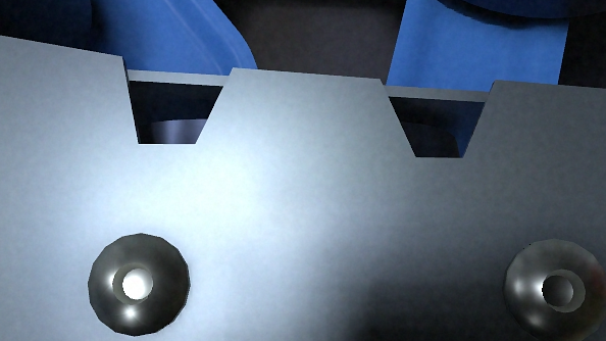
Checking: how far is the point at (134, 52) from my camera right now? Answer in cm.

Relative to the camera, the point at (134, 52) sits at a depth of 12.9 centimetres.

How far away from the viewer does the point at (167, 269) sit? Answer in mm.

Measured from the camera, the point at (167, 269) is 52 millimetres away.

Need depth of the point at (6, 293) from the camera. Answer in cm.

From the lens, the point at (6, 293) is about 5.4 centimetres away.

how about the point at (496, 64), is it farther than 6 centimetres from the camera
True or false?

true

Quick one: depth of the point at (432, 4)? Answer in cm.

The distance between the lens and the point at (432, 4) is 12.7 centimetres.

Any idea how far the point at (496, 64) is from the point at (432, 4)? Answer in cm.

The Euclidean distance from the point at (496, 64) to the point at (432, 4) measures 1.7 centimetres.

